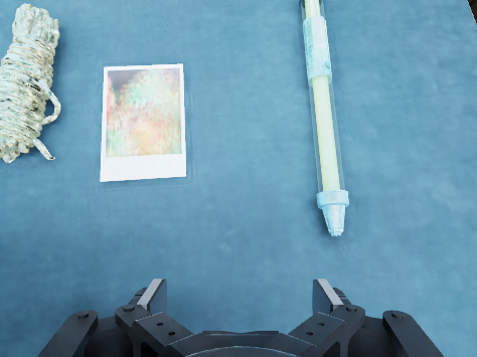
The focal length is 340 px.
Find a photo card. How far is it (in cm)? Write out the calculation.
Position in the image: (147, 113)
Opposite edges: (101, 124), (184, 121)
Size in the image = √((184 − 101)² + (124 − 121)²) = 83 px
Physical size ≈ 9.1 cm
Depth = focal length × physical size ÷ size in the image = 340 × 9.1 ÷ 83 = 37.3 cm
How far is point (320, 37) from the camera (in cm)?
38.8
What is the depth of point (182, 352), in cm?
10.7
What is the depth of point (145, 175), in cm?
36.0
